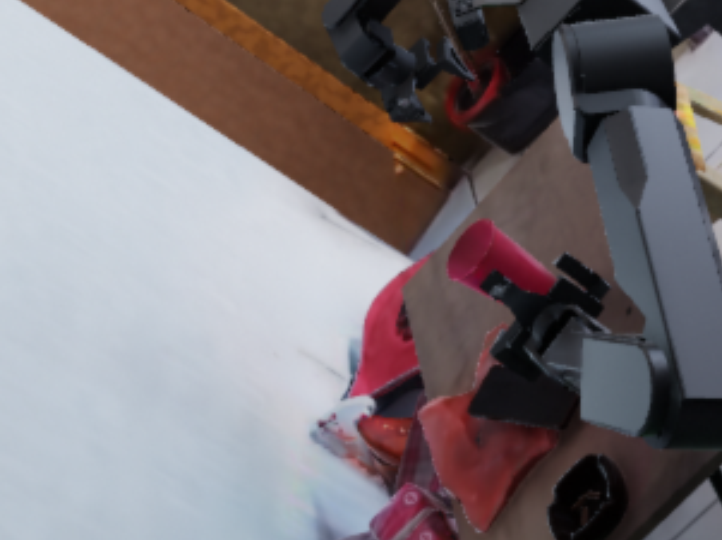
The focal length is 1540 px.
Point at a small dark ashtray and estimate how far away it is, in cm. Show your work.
Location: (617, 495)
Endpoints: (554, 537), (621, 470)
Apparent size = √((621 − 554)² + (537 − 470)²) = 95 px
Real size ≈ 10.5 cm
Distance from the camera = focal length × real size / apparent size = 1540 × 10.5 / 95 = 170.2 cm
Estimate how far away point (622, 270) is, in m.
1.419
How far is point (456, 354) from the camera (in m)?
2.130
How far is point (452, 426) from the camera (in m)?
1.985
